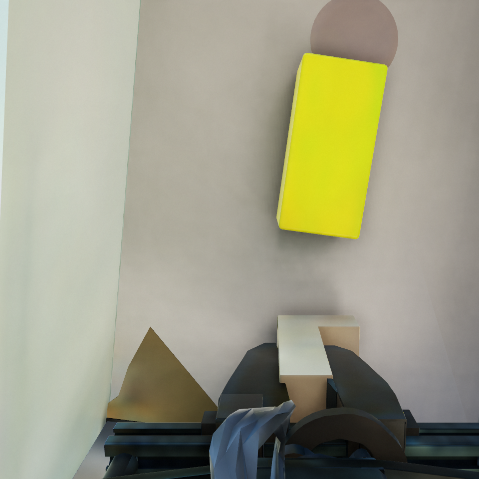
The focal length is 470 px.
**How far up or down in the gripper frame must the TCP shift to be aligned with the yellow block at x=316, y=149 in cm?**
Up 8 cm.

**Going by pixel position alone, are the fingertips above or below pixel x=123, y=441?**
Above.

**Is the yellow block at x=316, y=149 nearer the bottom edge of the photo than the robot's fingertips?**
No.

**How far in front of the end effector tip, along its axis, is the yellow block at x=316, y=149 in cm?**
Approximately 1 cm.

